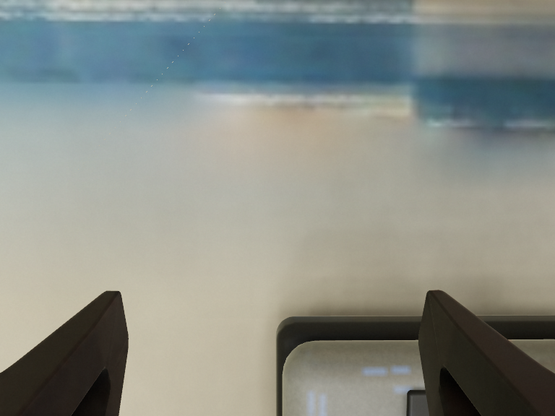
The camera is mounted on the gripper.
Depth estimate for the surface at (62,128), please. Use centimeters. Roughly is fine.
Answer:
82cm
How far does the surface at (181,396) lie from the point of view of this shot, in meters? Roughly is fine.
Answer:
0.87m
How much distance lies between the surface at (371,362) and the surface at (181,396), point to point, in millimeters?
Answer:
324mm
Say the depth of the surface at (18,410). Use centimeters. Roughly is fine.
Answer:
7cm
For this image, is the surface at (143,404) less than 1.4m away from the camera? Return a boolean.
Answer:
True
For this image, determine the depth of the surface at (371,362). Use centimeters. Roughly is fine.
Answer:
68cm
